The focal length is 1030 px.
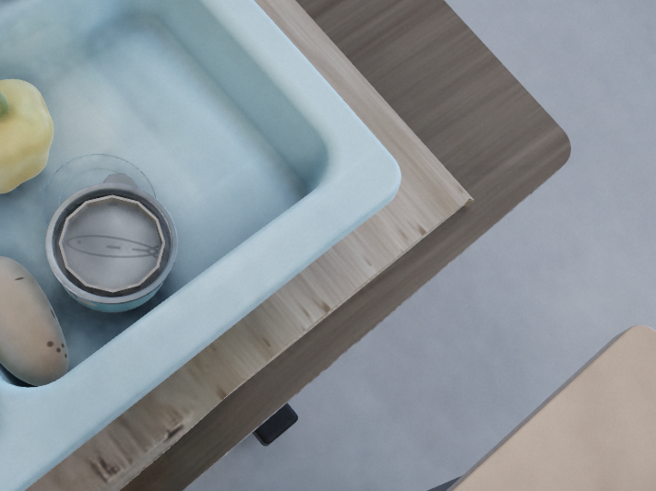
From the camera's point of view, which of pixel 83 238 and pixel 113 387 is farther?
pixel 83 238

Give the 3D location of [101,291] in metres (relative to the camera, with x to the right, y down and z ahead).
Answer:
(-0.115, 0.023, 0.523)

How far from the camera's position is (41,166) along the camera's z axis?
54.9 centimetres

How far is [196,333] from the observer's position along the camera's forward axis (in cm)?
49.8

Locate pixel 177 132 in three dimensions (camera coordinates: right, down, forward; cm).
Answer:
(-8.6, -6.5, 59.3)

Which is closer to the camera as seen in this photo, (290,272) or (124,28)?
(290,272)

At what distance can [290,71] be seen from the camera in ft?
1.830

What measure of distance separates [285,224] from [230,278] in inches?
1.62

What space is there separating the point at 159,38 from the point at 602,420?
13.91 inches

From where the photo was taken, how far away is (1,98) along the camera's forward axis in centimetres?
49.7

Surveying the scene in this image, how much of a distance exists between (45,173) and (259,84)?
0.127 meters

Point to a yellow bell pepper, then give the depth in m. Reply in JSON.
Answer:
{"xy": [7, 141], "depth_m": 0.509}

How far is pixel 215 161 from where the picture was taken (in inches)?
23.28

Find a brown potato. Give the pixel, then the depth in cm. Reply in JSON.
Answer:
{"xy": [18, 296], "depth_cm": 51.1}

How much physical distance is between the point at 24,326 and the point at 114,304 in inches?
1.75

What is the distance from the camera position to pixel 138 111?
0.593 m

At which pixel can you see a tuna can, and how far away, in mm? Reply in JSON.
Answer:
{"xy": [150, 274], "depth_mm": 528}

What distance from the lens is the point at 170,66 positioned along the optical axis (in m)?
0.606

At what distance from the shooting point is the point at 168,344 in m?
0.494
